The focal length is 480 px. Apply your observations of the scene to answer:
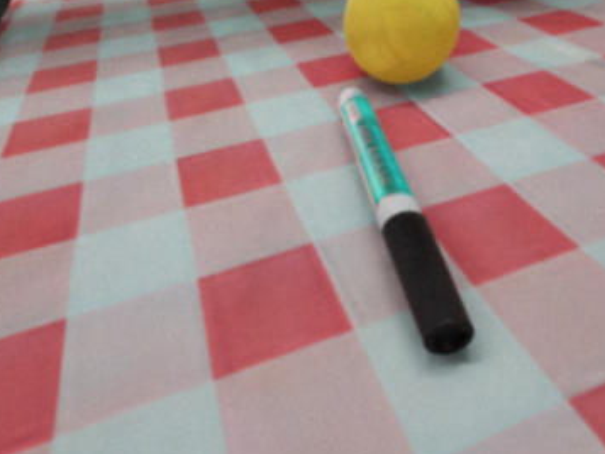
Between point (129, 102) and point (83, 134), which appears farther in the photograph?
point (129, 102)

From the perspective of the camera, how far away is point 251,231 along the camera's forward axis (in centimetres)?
18.0

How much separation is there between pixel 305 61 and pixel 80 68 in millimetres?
155

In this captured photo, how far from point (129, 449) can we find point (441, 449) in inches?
2.94

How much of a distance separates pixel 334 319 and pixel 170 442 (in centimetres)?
5.3

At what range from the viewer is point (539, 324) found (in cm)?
13.4

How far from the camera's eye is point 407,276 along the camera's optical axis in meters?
0.137

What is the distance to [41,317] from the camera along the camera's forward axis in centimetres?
16.1

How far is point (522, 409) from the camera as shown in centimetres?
11.7

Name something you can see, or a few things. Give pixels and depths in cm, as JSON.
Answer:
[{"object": "teal marker", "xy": [382, 161], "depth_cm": 17.7}, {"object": "yellow ball", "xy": [404, 41], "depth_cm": 22.6}]

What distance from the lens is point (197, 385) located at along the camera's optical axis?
0.442 ft

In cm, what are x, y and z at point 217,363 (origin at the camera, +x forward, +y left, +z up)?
(13.9, 2.3, -3.8)

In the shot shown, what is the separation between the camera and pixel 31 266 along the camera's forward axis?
180mm

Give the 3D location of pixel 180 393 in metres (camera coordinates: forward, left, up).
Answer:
(0.133, 0.032, -0.044)

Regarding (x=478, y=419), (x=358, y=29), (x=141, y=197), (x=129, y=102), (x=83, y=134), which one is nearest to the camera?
(x=478, y=419)

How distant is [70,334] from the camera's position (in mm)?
154

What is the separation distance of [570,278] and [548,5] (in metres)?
0.282
